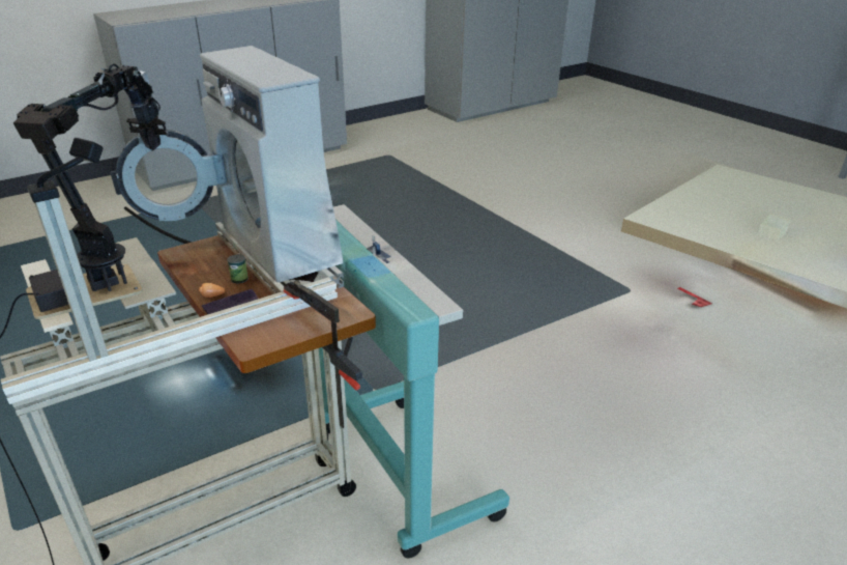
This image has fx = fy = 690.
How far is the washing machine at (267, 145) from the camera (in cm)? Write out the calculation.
True size ≈ 53.6 cm
Edge pixels: (255, 47), (285, 280)
Size in pixels = √((285 - 255)² + (280 - 47)²) = 235 px
Depth = focal length × true size / size in pixels = 690 × 53.6 / 235 = 157.4 cm
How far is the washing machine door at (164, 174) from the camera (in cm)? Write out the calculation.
True size ≈ 22.9 cm
Edge pixels: (128, 143), (201, 207)
Size in pixels = √((201 - 128)² + (207 - 143)²) = 97 px
Depth = focal length × true size / size in pixels = 690 × 22.9 / 97 = 162.9 cm
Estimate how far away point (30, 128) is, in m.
1.253
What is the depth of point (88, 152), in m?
1.167
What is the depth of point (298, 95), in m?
1.407
